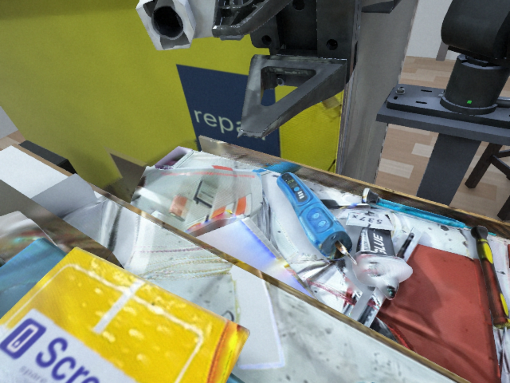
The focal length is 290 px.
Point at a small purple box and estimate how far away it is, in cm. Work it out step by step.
Pixel: (174, 156)
Endpoints: (162, 169), (188, 148)
Apparent size = √((188 − 162)² + (169 − 148)²) = 33 px
True size ≈ 5.0 cm
Depth = focal length × true size / apparent size = 290 × 5.0 / 33 = 43.9 cm
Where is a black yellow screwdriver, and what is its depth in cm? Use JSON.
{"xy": [481, 242], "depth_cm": 26.6}
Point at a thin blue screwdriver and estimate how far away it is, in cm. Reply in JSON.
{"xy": [388, 204], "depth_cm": 31.5}
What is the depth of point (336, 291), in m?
0.25
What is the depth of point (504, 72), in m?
0.35
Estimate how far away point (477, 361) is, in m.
0.20
